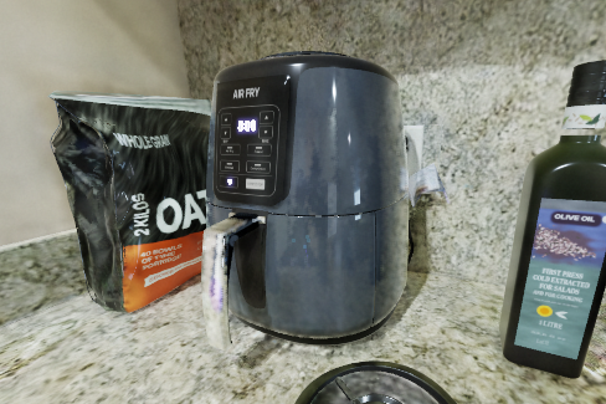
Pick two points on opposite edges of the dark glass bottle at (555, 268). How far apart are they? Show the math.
Physical size ≈ 24.2 cm
Edges: (531, 367), (589, 135)
Apparent size = sqrt((589 - 531)^2 + (367 - 135)^2) = 239 px
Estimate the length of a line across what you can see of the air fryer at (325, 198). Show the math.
Physical size ≈ 24.8 cm
Edges: (206, 198), (408, 198)
Apparent size = 408 - 206 = 202 px
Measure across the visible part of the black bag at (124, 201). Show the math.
Physical size ≈ 33.0 cm
Edges: (119, 311), (129, 94)
Apparent size = sqrt((129 - 119)^2 + (311 - 94)^2) = 217 px
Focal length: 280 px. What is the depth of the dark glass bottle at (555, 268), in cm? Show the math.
Depth = focal length * physical size / apparent size = 280 * 24.2 / 239 = 28.4 cm
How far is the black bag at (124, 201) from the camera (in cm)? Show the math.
Depth = focal length * physical size / apparent size = 280 * 33.0 / 217 = 42.6 cm
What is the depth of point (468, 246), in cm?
48.7
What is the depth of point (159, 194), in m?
0.445
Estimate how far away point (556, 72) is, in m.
0.383
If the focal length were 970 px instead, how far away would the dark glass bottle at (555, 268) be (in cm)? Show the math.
Depth = focal length * physical size / apparent size = 970 * 24.2 / 239 = 98.2 cm
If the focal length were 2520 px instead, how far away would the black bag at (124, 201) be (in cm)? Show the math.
Depth = focal length * physical size / apparent size = 2520 * 33.0 / 217 = 383.2 cm
